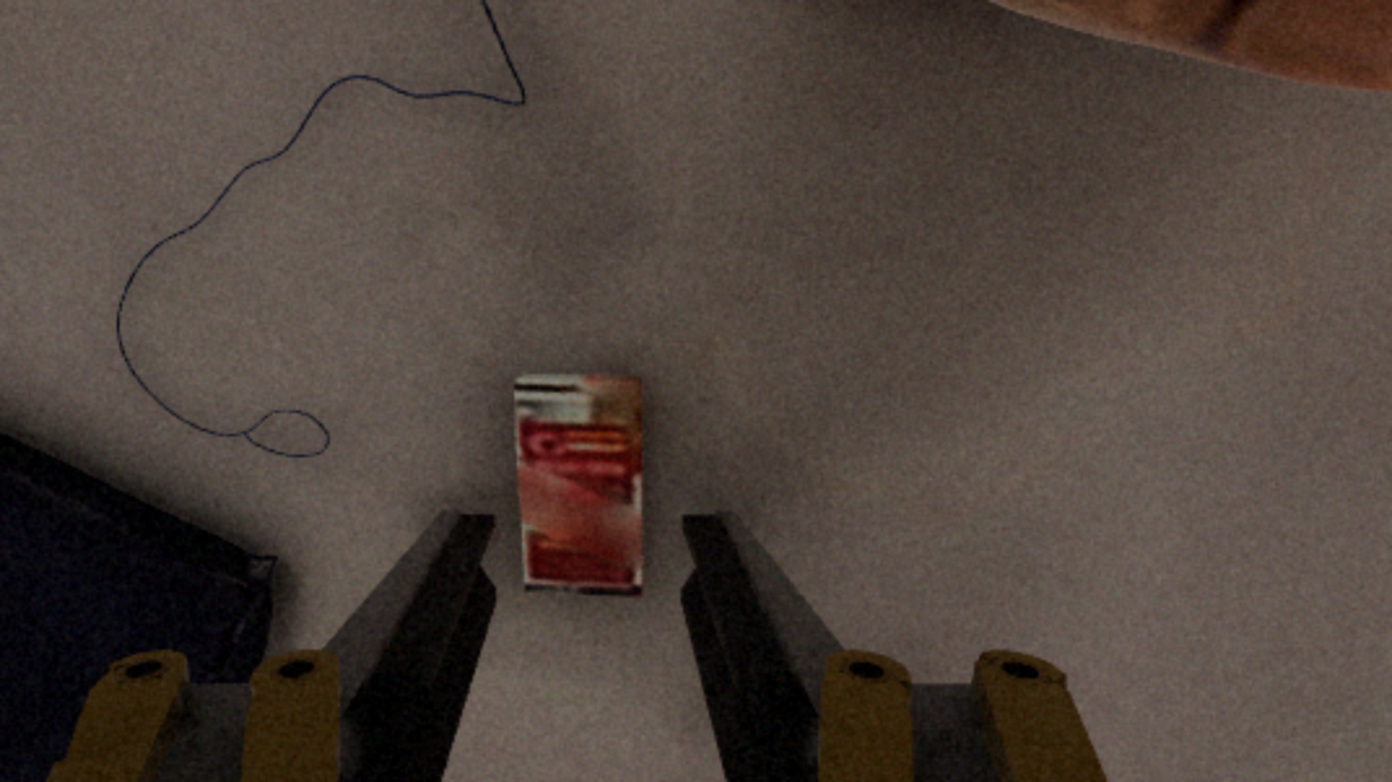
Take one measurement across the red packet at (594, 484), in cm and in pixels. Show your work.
True size ~ 2.8 cm
Opposite edges: (519, 486), (640, 484)
Size in the image = sqrt((640 - 519)**2 + (486 - 484)**2) = 121 px
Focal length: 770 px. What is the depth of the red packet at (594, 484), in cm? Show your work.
Depth = focal length * true size / size in the image = 770 * 2.8 / 121 = 17.8 cm
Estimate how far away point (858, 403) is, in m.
0.17
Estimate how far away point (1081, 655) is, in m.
0.21
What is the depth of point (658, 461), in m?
0.18
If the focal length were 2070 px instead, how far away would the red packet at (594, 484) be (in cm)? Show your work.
Depth = focal length * true size / size in the image = 2070 * 2.8 / 121 = 47.9 cm
